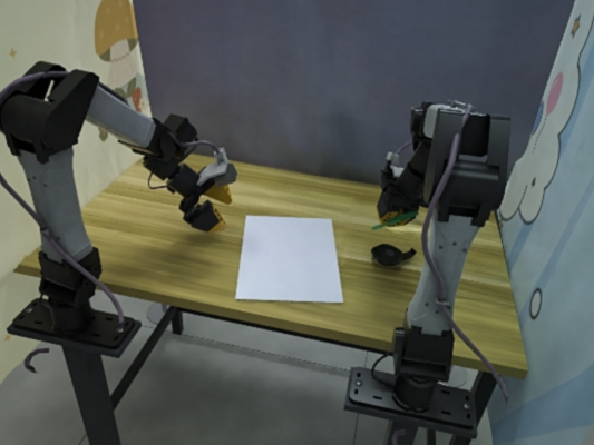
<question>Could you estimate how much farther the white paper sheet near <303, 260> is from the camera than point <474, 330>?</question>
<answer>14.5 cm</answer>
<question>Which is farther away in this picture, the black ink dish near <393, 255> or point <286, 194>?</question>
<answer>Point <286, 194></answer>
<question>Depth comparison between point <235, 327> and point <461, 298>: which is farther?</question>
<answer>Point <235, 327></answer>
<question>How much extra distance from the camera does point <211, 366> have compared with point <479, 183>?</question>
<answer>114.3 cm</answer>
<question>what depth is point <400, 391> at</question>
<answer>76.4 cm</answer>
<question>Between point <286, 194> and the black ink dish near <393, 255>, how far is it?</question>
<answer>36.0 cm</answer>
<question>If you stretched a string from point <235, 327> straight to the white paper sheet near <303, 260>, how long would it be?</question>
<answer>92.4 cm</answer>
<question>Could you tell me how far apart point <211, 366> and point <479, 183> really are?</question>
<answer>138.0 cm</answer>
